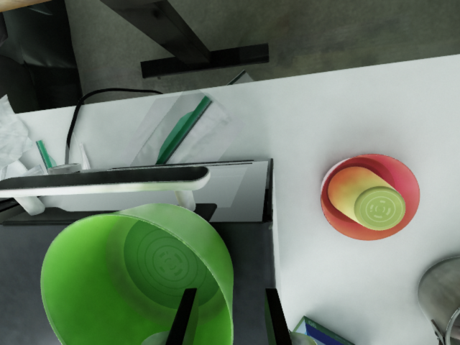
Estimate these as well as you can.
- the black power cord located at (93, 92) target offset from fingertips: left: 26.7 cm / up: 17.5 cm / forward: 30.3 cm
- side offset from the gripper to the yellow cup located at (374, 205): right: 16.2 cm
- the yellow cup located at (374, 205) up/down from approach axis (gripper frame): up: 1.7 cm
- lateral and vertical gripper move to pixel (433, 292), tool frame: right: 28.2 cm / down: 12.3 cm
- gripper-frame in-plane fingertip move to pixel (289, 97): right: 8.4 cm / up: 15.3 cm
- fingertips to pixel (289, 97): 28.4 cm
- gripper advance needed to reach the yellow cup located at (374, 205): 12.0 cm
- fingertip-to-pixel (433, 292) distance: 34.1 cm
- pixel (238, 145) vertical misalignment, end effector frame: up: 7.9 cm
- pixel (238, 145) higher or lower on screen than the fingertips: higher
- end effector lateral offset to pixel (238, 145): right: 0.5 cm
